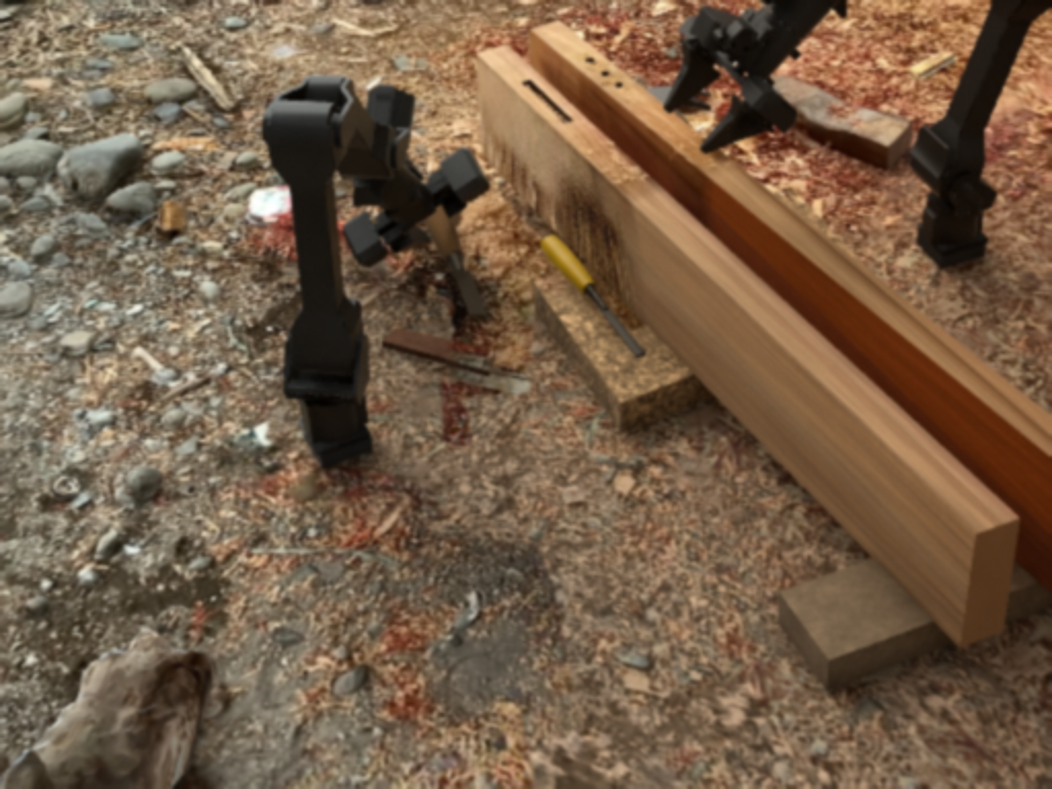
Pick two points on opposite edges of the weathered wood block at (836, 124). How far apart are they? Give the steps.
Actual span ≈ 7.0 cm
Edge pixels: (828, 147), (845, 100)
Apparent span = sqrt((845 - 828)^2 + (147 - 100)^2) = 50 px
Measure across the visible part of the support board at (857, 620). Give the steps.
Actual span ≈ 12.5 cm
Edge pixels: (794, 645), (913, 600)
Apparent span = sqrt((913 - 794)^2 + (645 - 600)^2) = 127 px
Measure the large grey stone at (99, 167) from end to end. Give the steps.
Actual span ≈ 11.0 cm
Edge pixels: (62, 178), (141, 156)
Apparent span = sqrt((141 - 62)^2 + (178 - 156)^2) = 82 px
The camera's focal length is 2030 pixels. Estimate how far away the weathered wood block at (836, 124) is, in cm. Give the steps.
Distance = focal length * actual span / apparent span = 2030 * 7.0 / 50 = 284.2 cm
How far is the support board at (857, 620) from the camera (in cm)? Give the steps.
Distance = focal length * actual span / apparent span = 2030 * 12.5 / 127 = 199.8 cm
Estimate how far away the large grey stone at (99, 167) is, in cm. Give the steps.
Distance = focal length * actual span / apparent span = 2030 * 11.0 / 82 = 272.3 cm
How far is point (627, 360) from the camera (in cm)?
230.5
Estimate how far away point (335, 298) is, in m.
2.166
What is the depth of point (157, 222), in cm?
261.1
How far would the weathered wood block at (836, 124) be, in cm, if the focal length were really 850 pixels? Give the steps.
Distance = focal length * actual span / apparent span = 850 * 7.0 / 50 = 119.0 cm
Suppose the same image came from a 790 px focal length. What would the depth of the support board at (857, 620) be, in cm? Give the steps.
Distance = focal length * actual span / apparent span = 790 * 12.5 / 127 = 77.8 cm
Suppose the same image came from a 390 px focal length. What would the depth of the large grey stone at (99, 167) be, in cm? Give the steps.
Distance = focal length * actual span / apparent span = 390 * 11.0 / 82 = 52.3 cm
